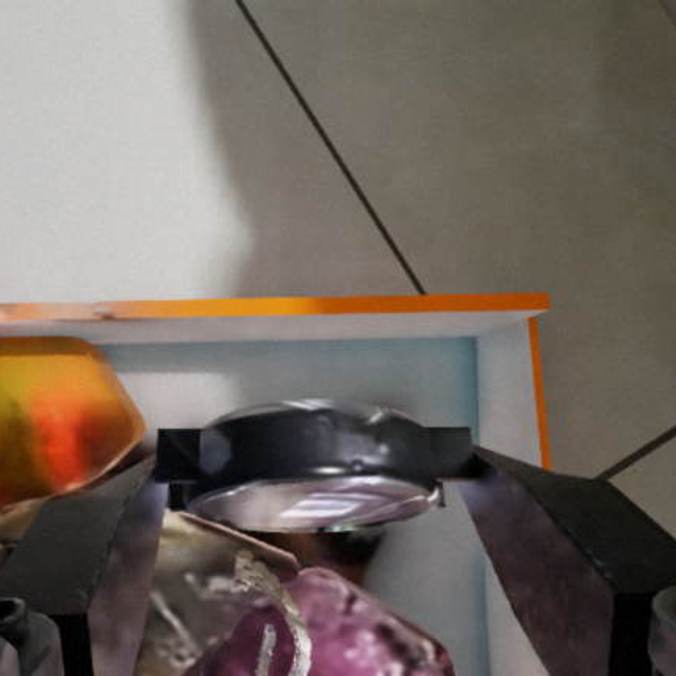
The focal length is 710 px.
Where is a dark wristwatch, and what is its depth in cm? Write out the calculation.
Location: (368, 459)
Opposite edges: (155, 465), (474, 465)
Size in pixels = 474 − 155 = 319 px
Physical size ≈ 5.3 cm
Depth = focal length × physical size ÷ size in pixels = 710 × 5.3 ÷ 319 = 11.8 cm
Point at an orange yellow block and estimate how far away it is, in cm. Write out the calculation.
Location: (71, 421)
Opposite edges: (64, 336), (64, 490)
Size in pixels = 490 − 336 = 154 px
Physical size ≈ 5.0 cm
Depth = focal length × physical size ÷ size in pixels = 710 × 5.0 ÷ 154 = 23.1 cm
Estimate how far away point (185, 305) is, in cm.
17.1
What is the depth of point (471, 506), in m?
0.121
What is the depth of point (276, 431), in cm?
11.0
